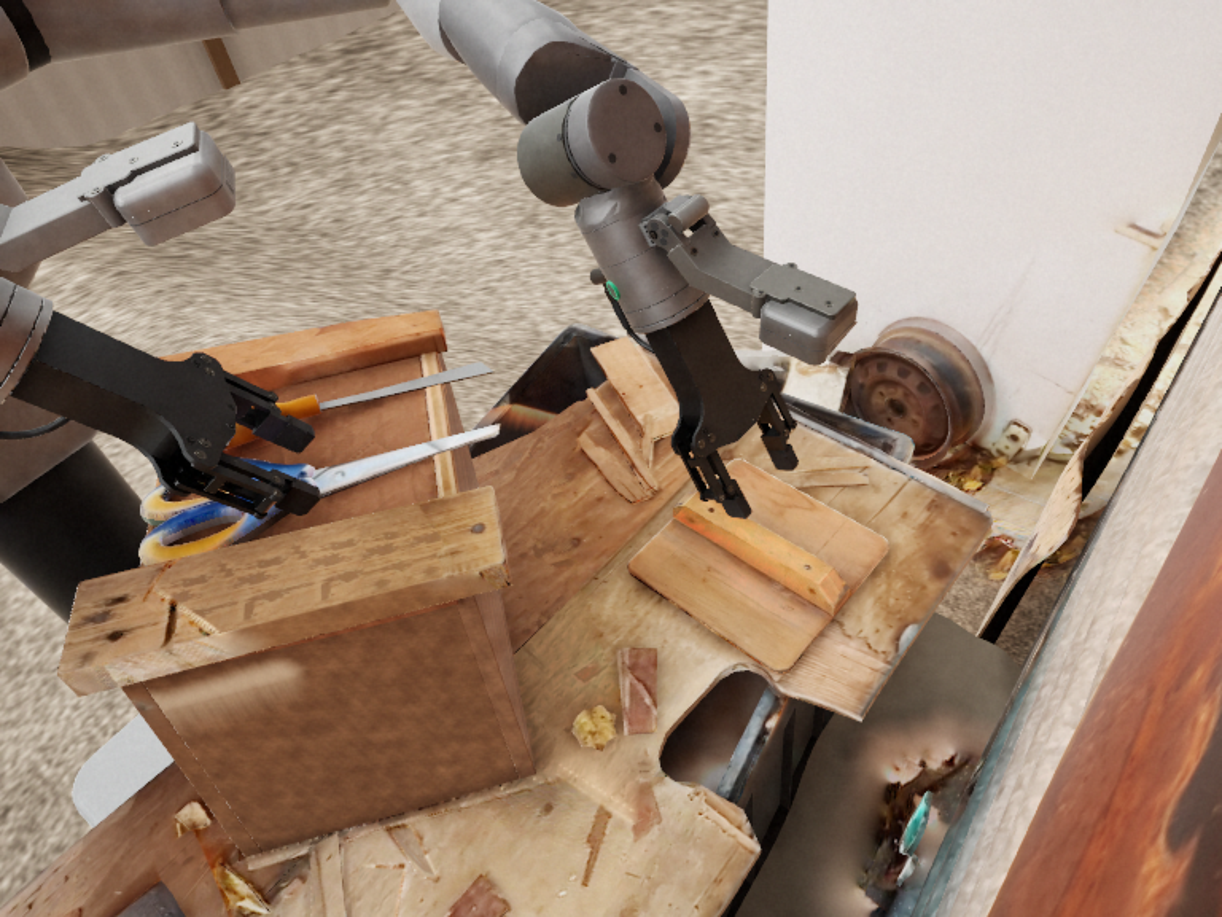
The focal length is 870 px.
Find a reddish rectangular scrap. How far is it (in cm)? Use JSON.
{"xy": [635, 715], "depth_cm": 61.2}
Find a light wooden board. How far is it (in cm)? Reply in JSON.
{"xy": [751, 572], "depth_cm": 67.0}
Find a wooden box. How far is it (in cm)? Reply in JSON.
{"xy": [330, 653], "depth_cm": 45.4}
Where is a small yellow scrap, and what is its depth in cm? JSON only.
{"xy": [586, 731], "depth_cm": 60.6}
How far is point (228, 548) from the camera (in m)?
0.456
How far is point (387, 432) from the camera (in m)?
0.541
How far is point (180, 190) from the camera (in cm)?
35.4
